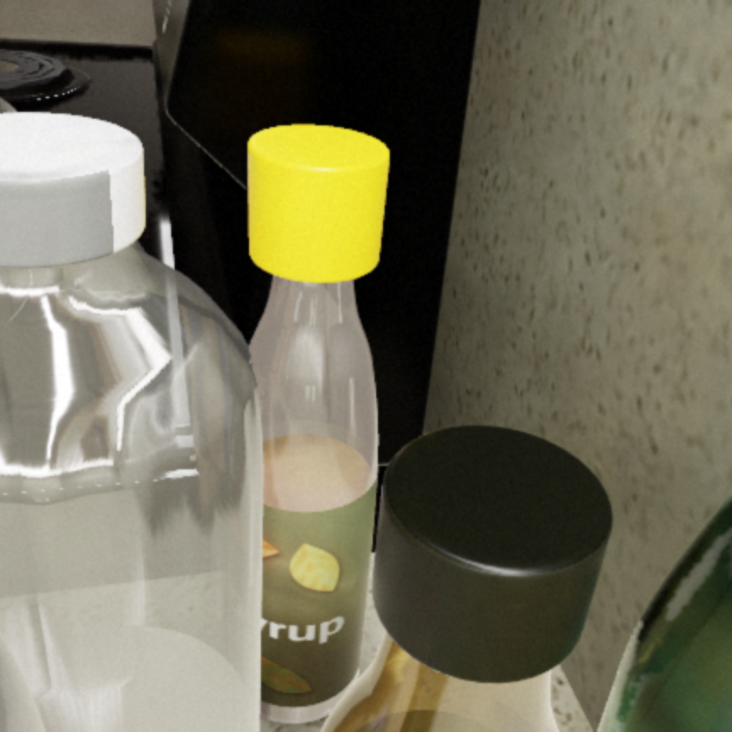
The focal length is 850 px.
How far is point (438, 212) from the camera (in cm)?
29.9
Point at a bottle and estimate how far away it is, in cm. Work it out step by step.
Pixel: (451, 534)
Opposite edges: (373, 569), (584, 621)
Apparent size = sqrt((584 - 373)^2 + (621 - 569)^2) = 217 px
Physical size: about 2.9 cm
Depth = focal length * physical size / apparent size = 850 * 2.9 / 217 = 11.4 cm
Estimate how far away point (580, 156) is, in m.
0.296
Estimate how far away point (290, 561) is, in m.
0.255
